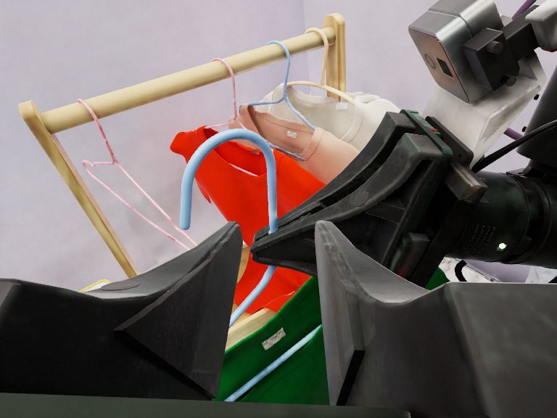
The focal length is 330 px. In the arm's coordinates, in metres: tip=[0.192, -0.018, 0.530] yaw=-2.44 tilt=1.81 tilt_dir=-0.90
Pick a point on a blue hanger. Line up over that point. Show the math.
Blue hanger: at (187, 197)
Going straight down, the gripper lands: below the image
Gap right in the image ≈ -0.046 m
Gap up in the image ≈ 0.015 m
Image right, in the arm's axes = (cos(yaw), sin(yaw)) = (cos(-2.44), sin(-2.44)) = (-0.764, -0.645)
Image up, in the arm's axes = (-sin(yaw), cos(yaw)) = (0.645, -0.764)
Move = gap right × image right + gap up × image up = -0.046 × (-0.764, -0.645) + 0.015 × (0.645, -0.764) = (0.045, 0.018) m
Goal = tip + move = (0.192, -0.018) + (0.045, 0.018) = (0.237, 0.000) m
Length of the move = √(0.045² + 0.018²) = 0.048 m
Already lined up (within 0.02 m)? 0.048 ≥ 0.02, so no
